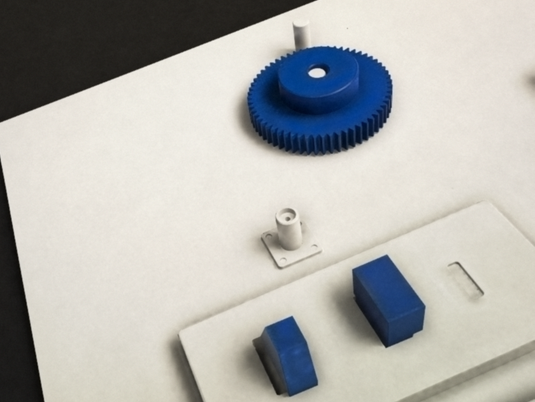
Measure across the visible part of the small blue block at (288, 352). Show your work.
Actual span ≈ 2.2 cm
Edges: (274, 323), (307, 389)
Apparent span = sqrt((307 - 274)^2 + (389 - 323)^2) = 74 px
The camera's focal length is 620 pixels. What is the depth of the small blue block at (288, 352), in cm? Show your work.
Depth = focal length * actual span / apparent span = 620 * 2.2 / 74 = 18.4 cm
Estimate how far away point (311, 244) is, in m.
0.226
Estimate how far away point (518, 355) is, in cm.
18.3
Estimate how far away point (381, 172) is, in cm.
24.4
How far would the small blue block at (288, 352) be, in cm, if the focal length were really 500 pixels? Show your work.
Depth = focal length * actual span / apparent span = 500 * 2.2 / 74 = 14.9 cm
